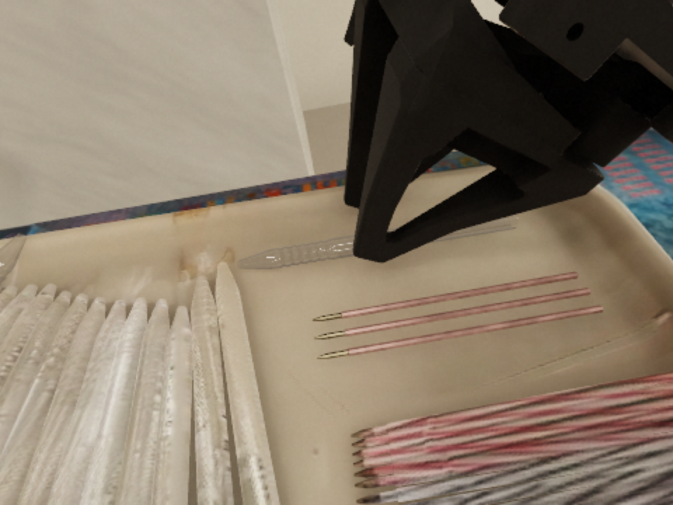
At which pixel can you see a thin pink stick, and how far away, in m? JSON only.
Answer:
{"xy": [511, 324], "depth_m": 0.129}

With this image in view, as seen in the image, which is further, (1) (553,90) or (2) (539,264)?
(2) (539,264)

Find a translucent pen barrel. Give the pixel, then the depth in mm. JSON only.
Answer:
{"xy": [208, 466], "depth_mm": 109}

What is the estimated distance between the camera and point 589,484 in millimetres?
97

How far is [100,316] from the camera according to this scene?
15.5 cm

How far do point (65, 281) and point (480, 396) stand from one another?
0.626 ft

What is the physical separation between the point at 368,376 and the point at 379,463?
2.8 centimetres

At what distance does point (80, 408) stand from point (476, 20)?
16.1 cm

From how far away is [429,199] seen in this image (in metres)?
0.17

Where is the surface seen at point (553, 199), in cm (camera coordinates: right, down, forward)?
(6.4, -1.6, 10.3)

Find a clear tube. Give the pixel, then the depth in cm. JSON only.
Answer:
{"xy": [331, 248], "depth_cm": 15.8}

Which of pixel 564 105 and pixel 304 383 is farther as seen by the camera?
pixel 304 383

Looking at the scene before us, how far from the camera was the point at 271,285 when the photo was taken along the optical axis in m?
0.16

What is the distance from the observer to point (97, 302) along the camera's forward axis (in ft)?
0.52

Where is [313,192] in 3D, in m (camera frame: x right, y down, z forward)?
(-0.011, -0.029, 0.174)

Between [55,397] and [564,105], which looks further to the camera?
[55,397]

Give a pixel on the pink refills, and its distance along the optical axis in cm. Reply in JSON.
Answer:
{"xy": [433, 446], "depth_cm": 10.9}

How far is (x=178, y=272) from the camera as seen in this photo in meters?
0.17

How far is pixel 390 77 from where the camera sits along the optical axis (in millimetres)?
82

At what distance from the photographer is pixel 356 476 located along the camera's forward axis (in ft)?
0.35

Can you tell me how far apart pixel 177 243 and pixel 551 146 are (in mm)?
160
